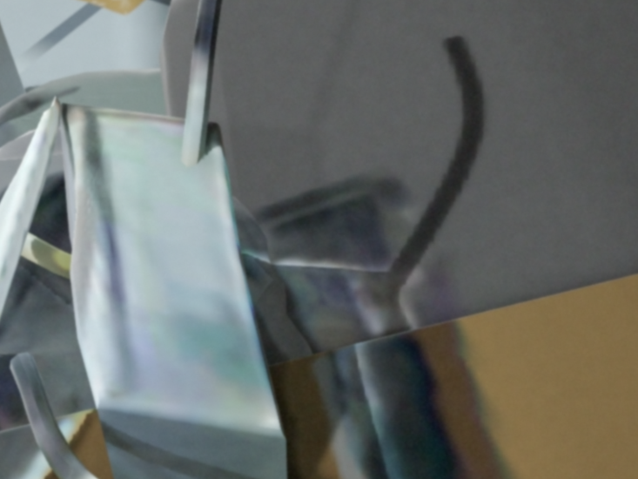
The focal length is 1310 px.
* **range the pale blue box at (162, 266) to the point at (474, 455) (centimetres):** 11
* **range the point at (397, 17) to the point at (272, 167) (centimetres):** 12
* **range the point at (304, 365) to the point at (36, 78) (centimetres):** 101
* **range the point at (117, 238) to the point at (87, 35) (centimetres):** 105
